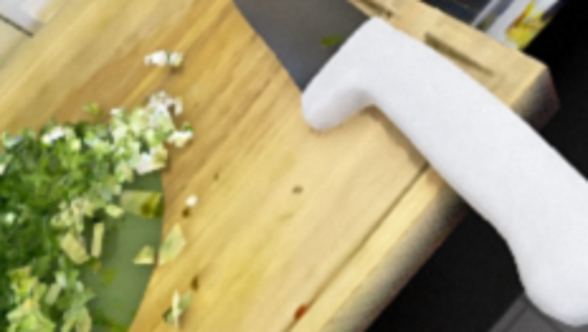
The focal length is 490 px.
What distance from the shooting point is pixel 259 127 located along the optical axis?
23.4cm

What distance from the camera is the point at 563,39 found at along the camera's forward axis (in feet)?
2.853

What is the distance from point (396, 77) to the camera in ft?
0.556

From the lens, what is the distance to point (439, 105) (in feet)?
0.498

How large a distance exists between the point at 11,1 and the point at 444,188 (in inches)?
14.14

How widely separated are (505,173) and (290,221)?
0.316 feet

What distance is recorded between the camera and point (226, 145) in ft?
0.794

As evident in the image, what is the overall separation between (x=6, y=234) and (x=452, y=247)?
736mm

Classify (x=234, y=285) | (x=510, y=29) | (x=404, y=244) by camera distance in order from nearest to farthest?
(x=404, y=244) → (x=234, y=285) → (x=510, y=29)

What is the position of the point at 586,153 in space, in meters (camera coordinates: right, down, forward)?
(0.513, -0.022, 0.765)

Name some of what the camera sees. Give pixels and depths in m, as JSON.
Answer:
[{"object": "knife", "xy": [558, 229], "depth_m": 0.114}]

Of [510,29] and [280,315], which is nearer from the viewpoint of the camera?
[280,315]

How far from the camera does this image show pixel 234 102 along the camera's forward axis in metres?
0.252

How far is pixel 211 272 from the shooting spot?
0.706 ft

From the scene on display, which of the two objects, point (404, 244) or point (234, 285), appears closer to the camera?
point (404, 244)

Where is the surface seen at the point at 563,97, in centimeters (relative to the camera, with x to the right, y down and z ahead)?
(50.7, -12.8, 82.6)

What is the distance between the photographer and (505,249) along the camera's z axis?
78.6 centimetres

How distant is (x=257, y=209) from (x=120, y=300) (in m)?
0.072
